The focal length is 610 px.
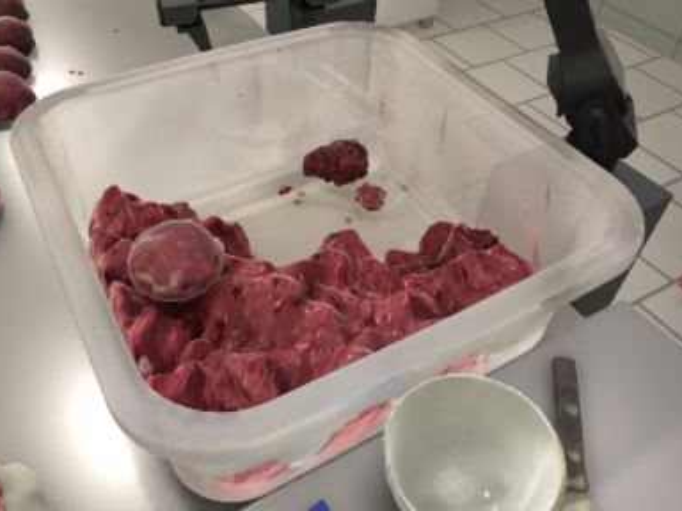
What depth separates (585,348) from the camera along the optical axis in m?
0.471

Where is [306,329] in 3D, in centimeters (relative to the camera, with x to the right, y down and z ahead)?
(-2.5, 5.3, 43.2)

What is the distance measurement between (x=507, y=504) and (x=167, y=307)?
0.898 feet

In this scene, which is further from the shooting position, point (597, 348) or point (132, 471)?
point (597, 348)

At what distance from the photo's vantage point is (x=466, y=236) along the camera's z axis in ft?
1.775

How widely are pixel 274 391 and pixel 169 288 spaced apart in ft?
0.335

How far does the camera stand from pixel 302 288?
1.517 ft

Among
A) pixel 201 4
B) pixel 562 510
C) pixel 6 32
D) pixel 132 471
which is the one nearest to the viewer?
pixel 562 510

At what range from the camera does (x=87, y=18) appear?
0.916 meters

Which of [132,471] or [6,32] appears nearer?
[132,471]

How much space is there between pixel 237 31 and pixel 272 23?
178mm

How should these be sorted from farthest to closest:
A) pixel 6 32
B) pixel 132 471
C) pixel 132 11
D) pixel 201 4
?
pixel 132 11 > pixel 6 32 > pixel 201 4 > pixel 132 471

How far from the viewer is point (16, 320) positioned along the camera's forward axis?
1.695ft

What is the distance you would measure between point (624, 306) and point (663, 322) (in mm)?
1372

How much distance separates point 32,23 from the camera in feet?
2.941

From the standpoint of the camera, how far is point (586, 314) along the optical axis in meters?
0.795

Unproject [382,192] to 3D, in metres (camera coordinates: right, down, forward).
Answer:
(0.043, -0.066, 0.637)

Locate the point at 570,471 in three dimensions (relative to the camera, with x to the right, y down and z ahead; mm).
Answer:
(146, 138, 392)

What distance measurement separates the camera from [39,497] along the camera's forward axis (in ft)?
1.225

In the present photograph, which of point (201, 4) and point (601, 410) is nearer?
point (601, 410)

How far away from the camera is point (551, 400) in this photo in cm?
44.0

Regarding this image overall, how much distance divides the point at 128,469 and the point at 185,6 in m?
0.430

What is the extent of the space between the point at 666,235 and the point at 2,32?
189.1 cm
